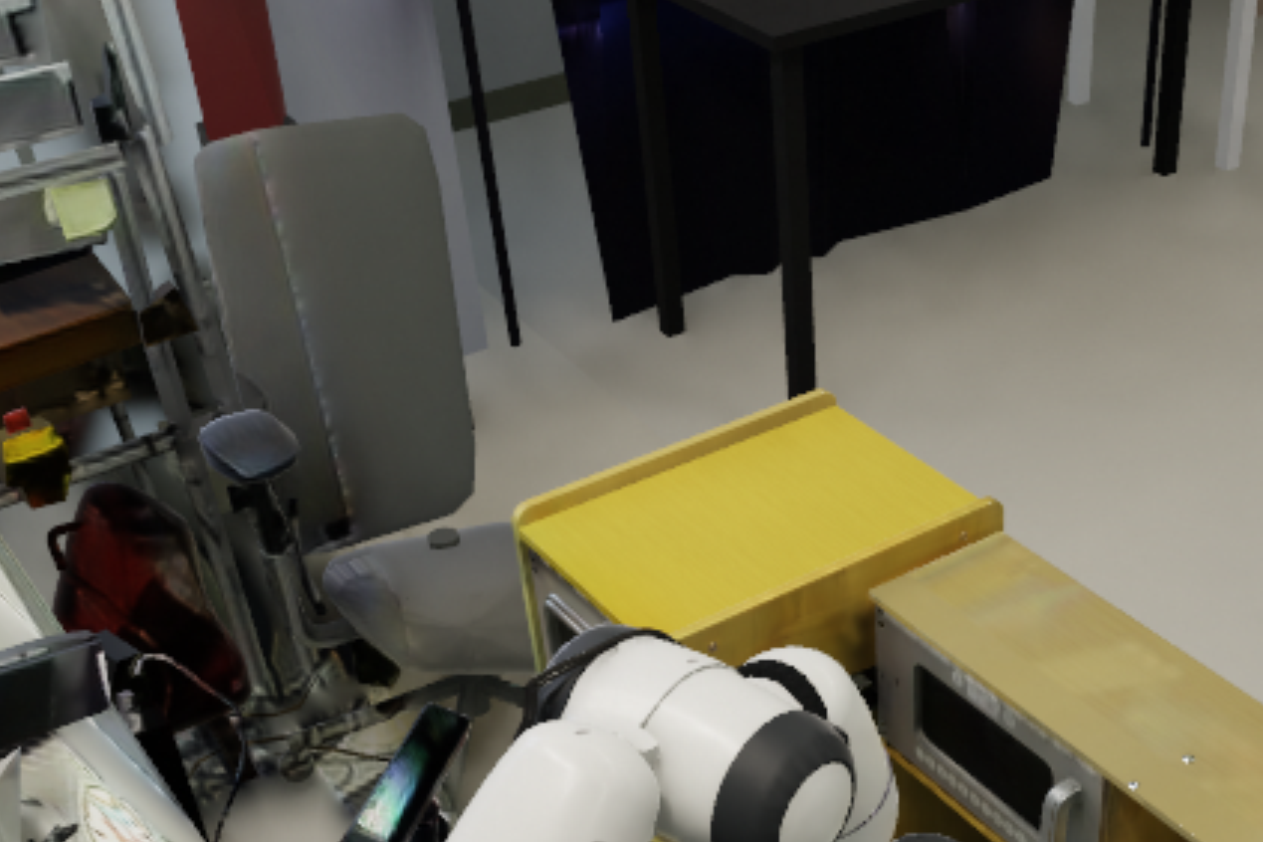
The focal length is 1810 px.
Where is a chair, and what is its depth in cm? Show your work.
Position in the image: (368, 243)
Opposite edges: (279, 126), (404, 713)
Span in pixels = √((404 - 279)² + (713 - 126)²) = 600 px
Actual span ≈ 94.7 cm
Depth = focal length × actual span / span in pixels = 1810 × 94.7 / 600 = 285.7 cm
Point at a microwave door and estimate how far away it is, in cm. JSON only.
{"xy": [1010, 777], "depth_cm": 163.3}
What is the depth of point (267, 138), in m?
2.630
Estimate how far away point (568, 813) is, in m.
1.002
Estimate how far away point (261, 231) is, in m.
2.671
